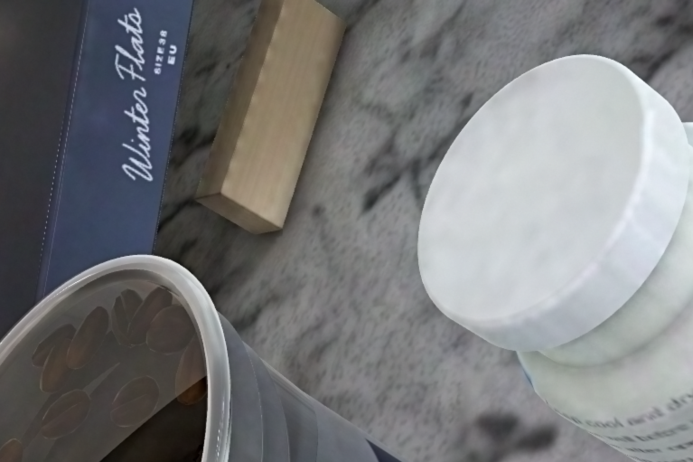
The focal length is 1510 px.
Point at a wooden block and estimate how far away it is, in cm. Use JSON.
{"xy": [282, 31], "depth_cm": 47.5}
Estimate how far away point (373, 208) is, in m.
0.44
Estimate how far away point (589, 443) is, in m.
0.33
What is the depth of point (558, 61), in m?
0.24
